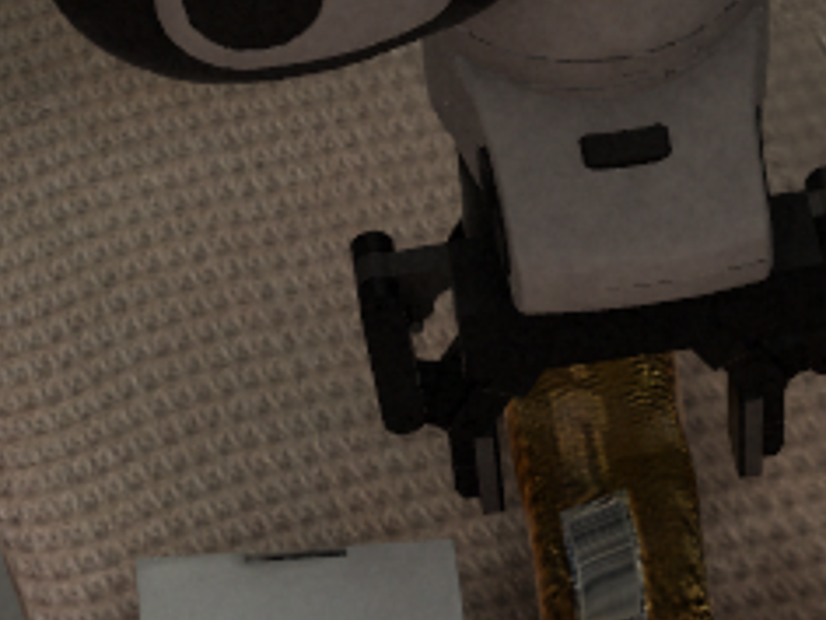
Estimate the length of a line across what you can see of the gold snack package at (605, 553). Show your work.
Real size ≈ 4.8 cm
Endpoints: (532, 565), (702, 538)
Size in the image = √((702 - 532)² + (565 - 538)²) = 172 px
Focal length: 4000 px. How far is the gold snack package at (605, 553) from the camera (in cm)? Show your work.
Distance from the camera = focal length × real size / size in the image = 4000 × 4.8 / 172 = 111.6 cm
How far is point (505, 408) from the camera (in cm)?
116.7
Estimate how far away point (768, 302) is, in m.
0.99
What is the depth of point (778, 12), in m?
1.30
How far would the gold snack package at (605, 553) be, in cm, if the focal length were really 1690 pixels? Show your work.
Distance from the camera = focal length × real size / size in the image = 1690 × 4.8 / 172 = 47.2 cm
